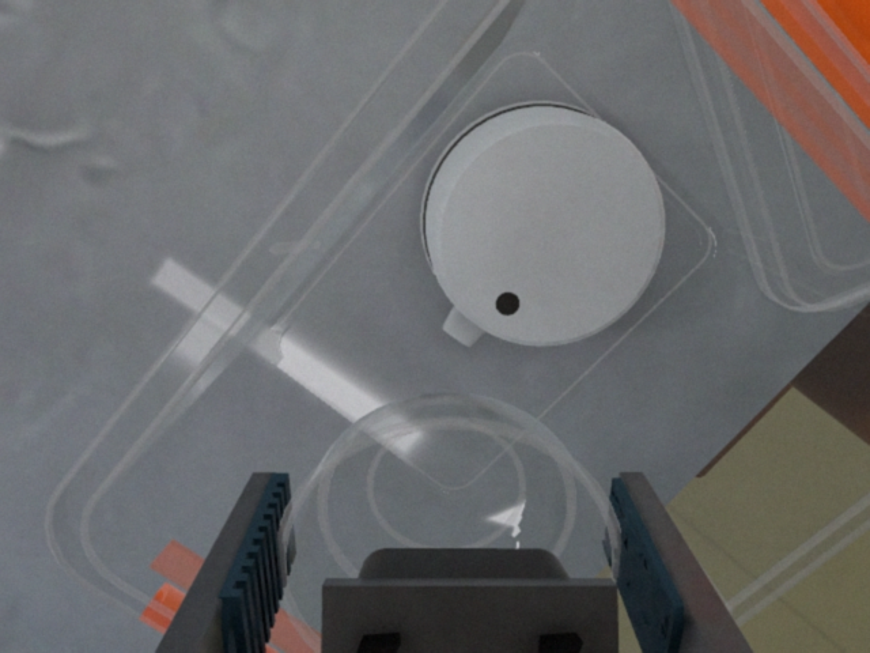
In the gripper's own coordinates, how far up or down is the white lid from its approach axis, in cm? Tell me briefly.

5.9 cm up.

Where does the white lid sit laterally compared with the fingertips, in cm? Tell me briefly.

Approximately 2.0 cm to the right.

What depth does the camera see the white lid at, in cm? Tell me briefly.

About 21.6 cm.

